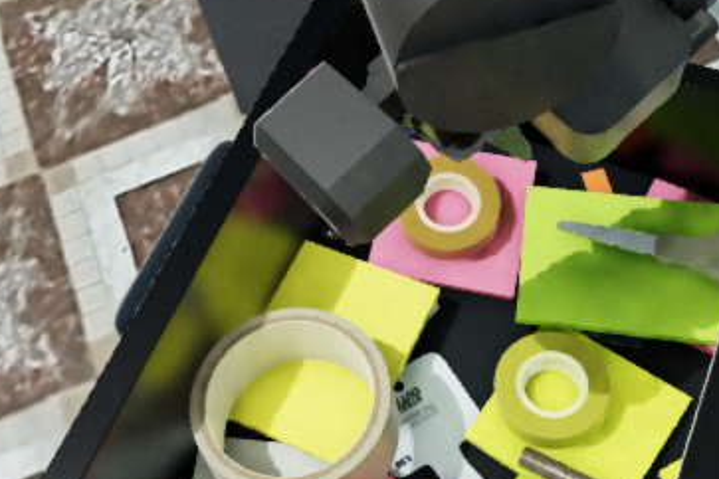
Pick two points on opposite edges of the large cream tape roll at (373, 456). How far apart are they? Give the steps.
True span ≈ 8.9 cm
Edges: (206, 462), (387, 371)
Apparent span = √((387 - 206)² + (462 - 371)²) = 203 px
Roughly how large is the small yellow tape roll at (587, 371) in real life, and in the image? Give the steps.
True span ≈ 5.4 cm
Edges: (552, 333), (552, 448)
Apparent span = 448 - 333 = 115 px
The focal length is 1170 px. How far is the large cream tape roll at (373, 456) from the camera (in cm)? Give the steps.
Depth = focal length · true span / apparent span = 1170 · 8.9 / 203 = 51.3 cm
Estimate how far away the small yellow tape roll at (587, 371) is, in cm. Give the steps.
Depth = focal length · true span / apparent span = 1170 · 5.4 / 115 = 54.9 cm
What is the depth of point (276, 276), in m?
0.600
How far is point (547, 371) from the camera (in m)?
0.565
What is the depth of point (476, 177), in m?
0.602
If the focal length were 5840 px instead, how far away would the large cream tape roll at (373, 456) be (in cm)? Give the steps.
Depth = focal length · true span / apparent span = 5840 · 8.9 / 203 = 256.0 cm
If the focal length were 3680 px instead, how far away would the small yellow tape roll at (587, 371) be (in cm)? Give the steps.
Depth = focal length · true span / apparent span = 3680 · 5.4 / 115 = 172.8 cm
